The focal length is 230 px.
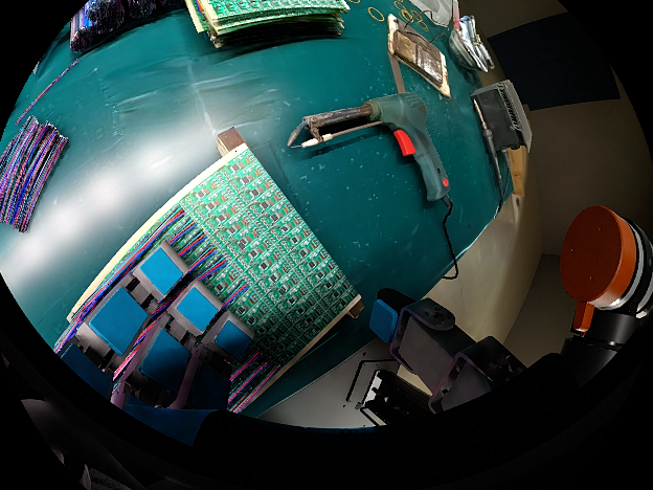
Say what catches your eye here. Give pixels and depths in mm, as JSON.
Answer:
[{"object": "dark brown bar", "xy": [230, 143], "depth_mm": 155}, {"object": "soldering iron stand", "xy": [400, 25], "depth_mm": 262}, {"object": "black soldering station", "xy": [504, 121], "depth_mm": 359}, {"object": "dark green soldering gun", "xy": [392, 109], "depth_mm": 228}]

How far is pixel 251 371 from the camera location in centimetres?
17.0

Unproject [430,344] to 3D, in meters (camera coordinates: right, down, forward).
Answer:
(0.048, 0.046, 0.094)

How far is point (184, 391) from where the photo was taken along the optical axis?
0.314ft

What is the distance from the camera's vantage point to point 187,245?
0.466 ft

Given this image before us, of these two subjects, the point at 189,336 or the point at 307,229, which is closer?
the point at 189,336

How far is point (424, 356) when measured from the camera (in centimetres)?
9.8

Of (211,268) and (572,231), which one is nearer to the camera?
(211,268)

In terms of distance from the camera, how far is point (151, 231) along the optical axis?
0.133 meters

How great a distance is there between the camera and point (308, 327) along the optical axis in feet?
0.626

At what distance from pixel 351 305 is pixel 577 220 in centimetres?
32.7

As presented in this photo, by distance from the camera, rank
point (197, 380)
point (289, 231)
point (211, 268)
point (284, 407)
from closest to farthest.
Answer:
point (197, 380) < point (211, 268) < point (289, 231) < point (284, 407)

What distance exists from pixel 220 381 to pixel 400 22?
0.529 metres

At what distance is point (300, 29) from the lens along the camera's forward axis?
18.9 centimetres

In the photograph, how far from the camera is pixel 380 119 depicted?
0.232 metres

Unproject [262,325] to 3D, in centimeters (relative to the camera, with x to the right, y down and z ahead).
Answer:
(-5.1, 6.3, 17.3)

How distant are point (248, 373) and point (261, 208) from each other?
0.135m
